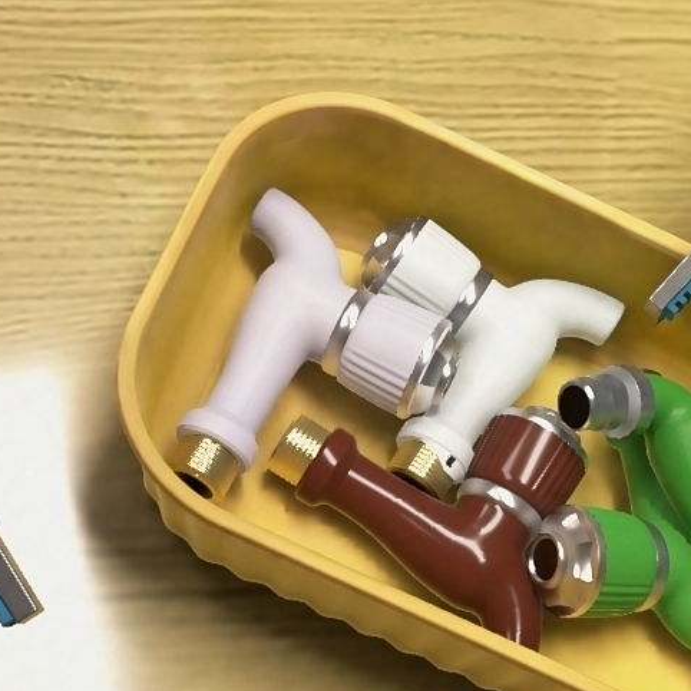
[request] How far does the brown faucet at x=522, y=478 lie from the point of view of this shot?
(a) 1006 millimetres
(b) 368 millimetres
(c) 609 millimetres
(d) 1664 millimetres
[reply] c
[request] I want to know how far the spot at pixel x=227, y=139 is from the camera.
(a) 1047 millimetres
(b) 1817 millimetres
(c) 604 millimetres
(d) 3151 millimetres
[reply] c
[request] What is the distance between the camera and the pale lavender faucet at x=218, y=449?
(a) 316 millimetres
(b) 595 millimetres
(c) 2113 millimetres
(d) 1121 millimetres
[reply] b
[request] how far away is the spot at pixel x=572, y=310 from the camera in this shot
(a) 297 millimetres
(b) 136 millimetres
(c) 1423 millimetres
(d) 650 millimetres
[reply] d
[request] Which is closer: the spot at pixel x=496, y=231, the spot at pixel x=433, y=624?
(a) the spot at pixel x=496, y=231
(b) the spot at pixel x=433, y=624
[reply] b
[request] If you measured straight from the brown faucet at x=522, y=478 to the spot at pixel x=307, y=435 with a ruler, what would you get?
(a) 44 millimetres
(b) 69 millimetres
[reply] b
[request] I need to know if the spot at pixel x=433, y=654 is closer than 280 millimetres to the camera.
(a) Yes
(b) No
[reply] b
